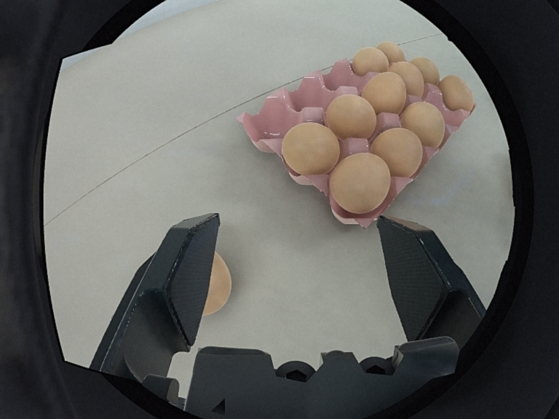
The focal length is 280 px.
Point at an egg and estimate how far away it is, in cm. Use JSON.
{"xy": [365, 179], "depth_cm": 17.0}
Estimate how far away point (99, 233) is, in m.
0.214
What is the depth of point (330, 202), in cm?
19.5
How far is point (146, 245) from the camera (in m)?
0.209
